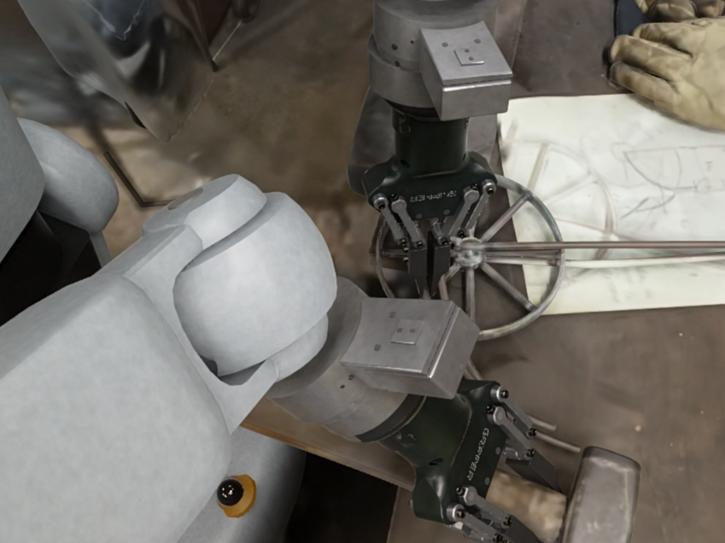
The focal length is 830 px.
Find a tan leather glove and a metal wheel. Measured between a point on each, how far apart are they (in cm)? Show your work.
Tan leather glove: pixel (719, 91), depth ~ 74.5 cm
Metal wheel: pixel (470, 253), depth ~ 69.9 cm
Difference in the image plane ~ 27.2 cm
Depth difference = 74.5 - 69.9 = 4.6 cm
Total distance = sqrt(difference in the image plane**2 + depth difference**2) = sqrt(27.2**2 + 4.6**2) = 27.6 cm
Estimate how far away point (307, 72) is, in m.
2.04
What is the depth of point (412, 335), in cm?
38.4
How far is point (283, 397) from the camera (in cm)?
41.3
